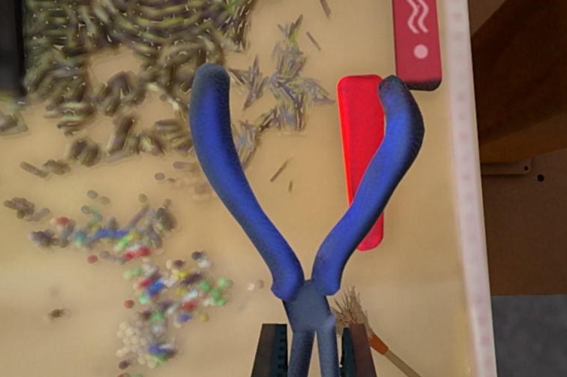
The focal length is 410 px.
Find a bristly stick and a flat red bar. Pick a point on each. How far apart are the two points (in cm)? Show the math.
Bristly stick: at (343, 321), depth ~ 18.9 cm
Flat red bar: at (415, 33), depth ~ 19.3 cm
Offset across the image ~ 13.8 cm
Depth offset = 19.3 - 18.9 = 0.4 cm
Distance = sqrt(offset across the image**2 + depth offset**2) = sqrt(13.8**2 + 0.4**2) = 13.8 cm
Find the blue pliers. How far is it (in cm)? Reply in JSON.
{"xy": [313, 312], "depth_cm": 14.7}
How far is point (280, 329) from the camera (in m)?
0.146
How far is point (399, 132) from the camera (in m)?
0.145
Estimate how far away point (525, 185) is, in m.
0.656
